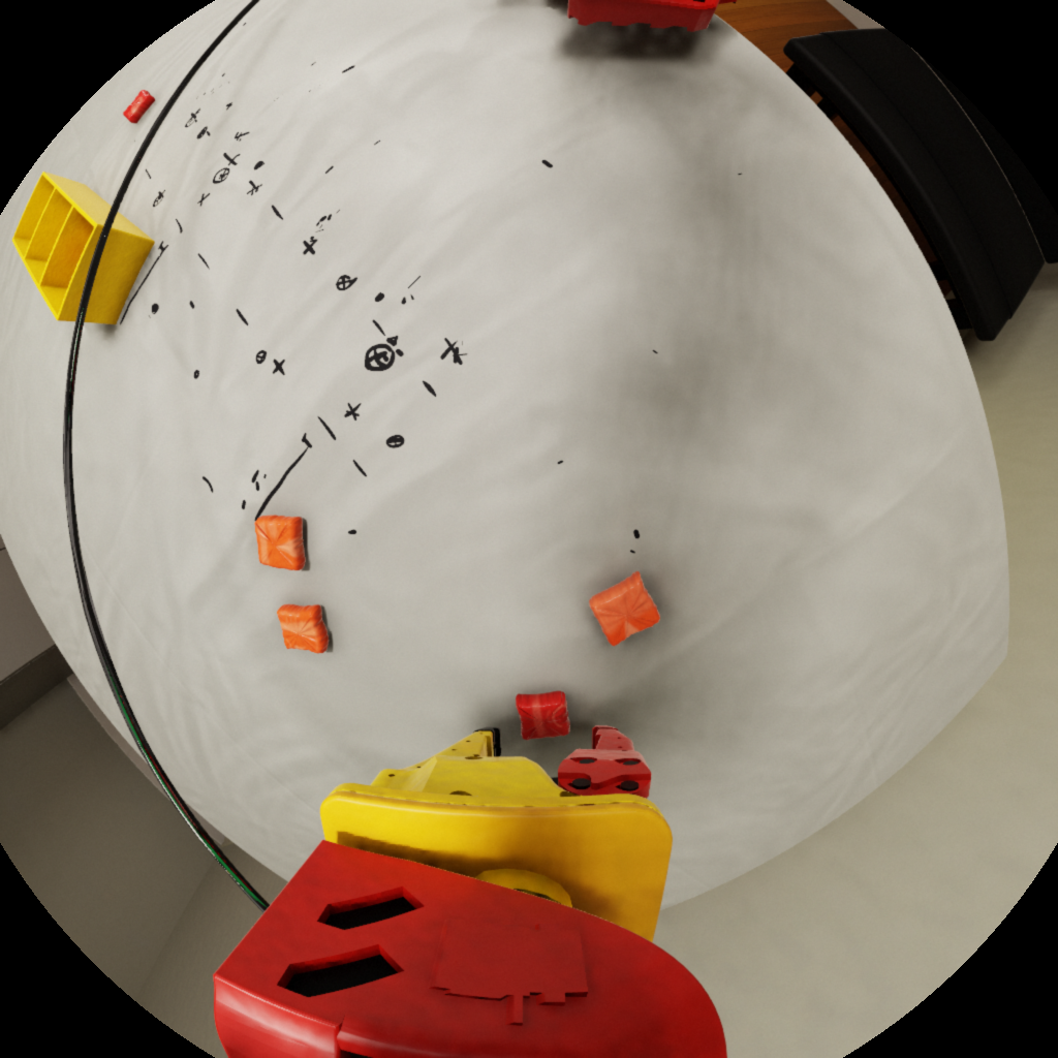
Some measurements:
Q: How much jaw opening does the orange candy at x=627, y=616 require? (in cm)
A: 2.1cm
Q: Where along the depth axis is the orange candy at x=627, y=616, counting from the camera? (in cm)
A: 14.8cm
